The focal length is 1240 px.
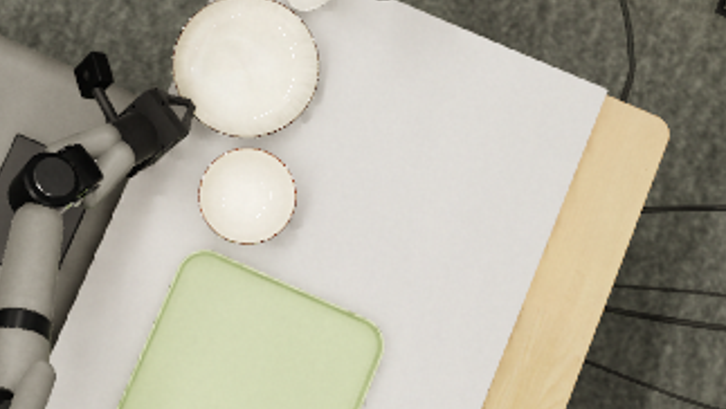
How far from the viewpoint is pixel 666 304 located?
88.37 inches

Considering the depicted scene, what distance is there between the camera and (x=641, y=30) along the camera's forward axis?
7.495 feet

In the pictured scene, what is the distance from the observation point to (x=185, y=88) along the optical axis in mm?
1504

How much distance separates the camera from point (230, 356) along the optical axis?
4.933 ft

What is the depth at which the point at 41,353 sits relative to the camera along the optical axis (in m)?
1.19

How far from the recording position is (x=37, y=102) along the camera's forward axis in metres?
1.91

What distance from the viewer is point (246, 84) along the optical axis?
5.012 feet

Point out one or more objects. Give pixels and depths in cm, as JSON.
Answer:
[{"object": "white ceramic bowl", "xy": [230, 194], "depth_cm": 151.5}, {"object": "light green tray", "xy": [223, 396], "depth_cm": 149.8}, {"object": "white ceramic saucer", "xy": [275, 61], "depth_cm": 153.6}]
